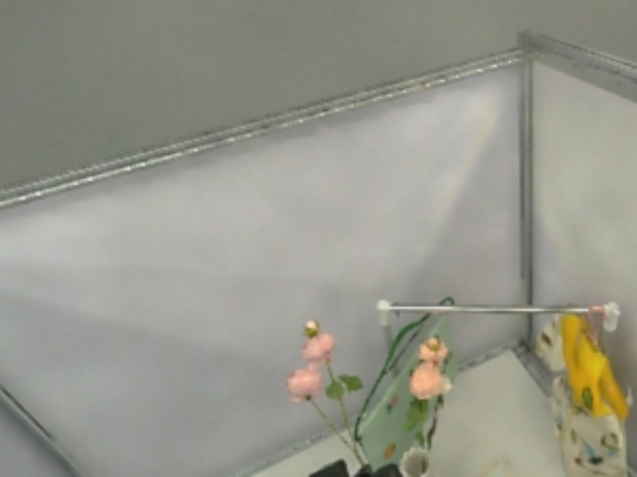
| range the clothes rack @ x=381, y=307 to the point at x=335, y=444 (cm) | 59.8 |
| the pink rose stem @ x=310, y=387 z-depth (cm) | 86.9 |
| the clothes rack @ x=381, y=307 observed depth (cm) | 102.2 |
